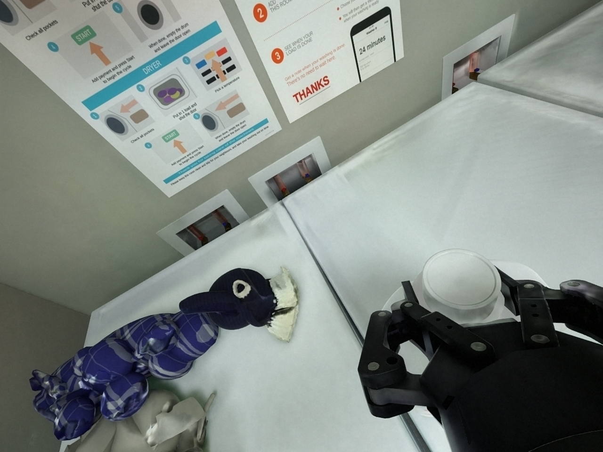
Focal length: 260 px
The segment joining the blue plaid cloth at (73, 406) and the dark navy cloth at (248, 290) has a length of 347 mm.
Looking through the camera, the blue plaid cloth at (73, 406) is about 453 mm away.
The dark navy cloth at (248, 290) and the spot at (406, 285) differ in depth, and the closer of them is the spot at (406, 285).
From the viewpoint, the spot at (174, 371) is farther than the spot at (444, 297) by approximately 334 mm.
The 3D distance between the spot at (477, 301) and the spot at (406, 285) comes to 53 mm.
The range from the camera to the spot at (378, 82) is 836 mm.
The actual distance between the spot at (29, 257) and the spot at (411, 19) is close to 1300 mm.
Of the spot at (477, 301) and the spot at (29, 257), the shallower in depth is the spot at (477, 301).
